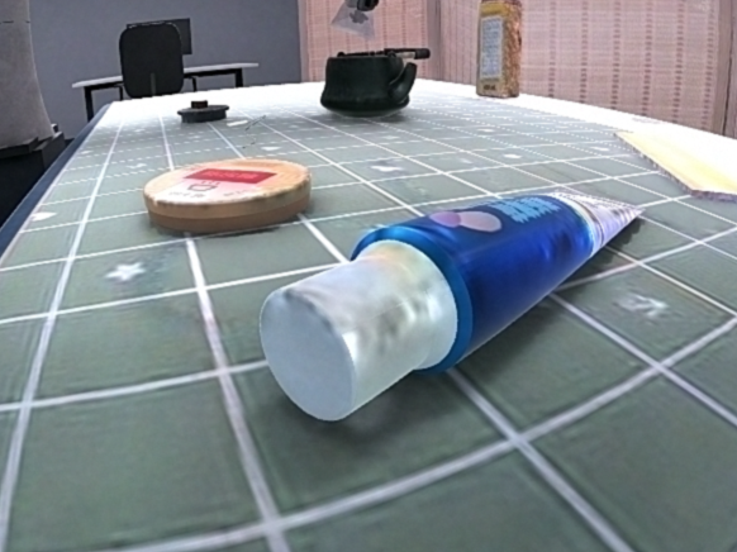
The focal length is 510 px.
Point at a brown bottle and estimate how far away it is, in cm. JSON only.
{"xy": [502, 66], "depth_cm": 68.4}
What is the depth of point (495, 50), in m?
0.682
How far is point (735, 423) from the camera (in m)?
0.081
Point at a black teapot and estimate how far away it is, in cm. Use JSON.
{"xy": [357, 75], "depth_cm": 47.8}
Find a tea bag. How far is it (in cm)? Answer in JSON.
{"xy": [357, 18], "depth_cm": 48.8}
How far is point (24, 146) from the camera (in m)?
0.456
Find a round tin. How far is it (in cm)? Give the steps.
Pixel: (255, 194)
Edges: (145, 205), (311, 186)
Span in pixels = sqrt((311 - 145)**2 + (205 - 186)**2) = 167 px
Real span ~ 7.4 cm
Distance = focal length * real span / span in pixels = 510 * 7.4 / 167 = 22.6 cm
